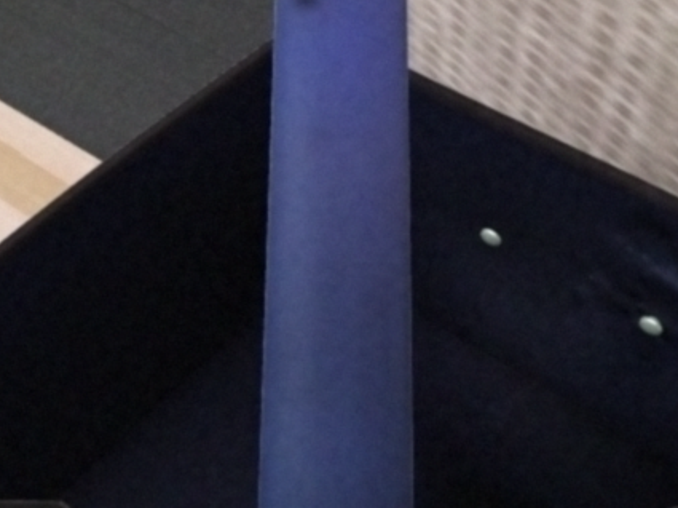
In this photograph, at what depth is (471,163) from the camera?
44.4cm

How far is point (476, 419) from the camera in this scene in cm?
54.6

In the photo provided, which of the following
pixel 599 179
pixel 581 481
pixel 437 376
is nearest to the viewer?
pixel 599 179

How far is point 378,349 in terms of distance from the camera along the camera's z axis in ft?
0.441

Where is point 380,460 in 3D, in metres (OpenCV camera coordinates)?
(0.005, 0.026, 0.131)

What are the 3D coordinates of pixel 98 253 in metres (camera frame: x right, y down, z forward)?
(-0.100, 0.000, 0.437)

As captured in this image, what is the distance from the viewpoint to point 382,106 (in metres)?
0.144

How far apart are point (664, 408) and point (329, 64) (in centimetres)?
39.4

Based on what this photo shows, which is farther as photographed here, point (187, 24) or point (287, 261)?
point (187, 24)

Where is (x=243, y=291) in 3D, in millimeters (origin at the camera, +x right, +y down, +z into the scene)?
(-51, 20, 555)

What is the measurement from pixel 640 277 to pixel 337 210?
0.317 m

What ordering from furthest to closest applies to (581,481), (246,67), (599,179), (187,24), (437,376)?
(187,24) → (437,376) → (581,481) → (246,67) → (599,179)

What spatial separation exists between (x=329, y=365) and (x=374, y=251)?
0.016 metres

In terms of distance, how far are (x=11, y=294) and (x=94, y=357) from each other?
79 millimetres

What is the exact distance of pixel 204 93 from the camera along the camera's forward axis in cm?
43.3

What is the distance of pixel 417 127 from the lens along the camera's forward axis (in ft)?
1.473

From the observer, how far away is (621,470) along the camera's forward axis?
0.527 meters

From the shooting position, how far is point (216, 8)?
1.831 meters

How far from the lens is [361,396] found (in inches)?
5.20

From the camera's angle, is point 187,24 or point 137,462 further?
point 187,24

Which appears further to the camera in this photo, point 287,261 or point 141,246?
point 141,246

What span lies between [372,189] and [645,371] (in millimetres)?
374

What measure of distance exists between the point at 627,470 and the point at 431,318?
0.418ft
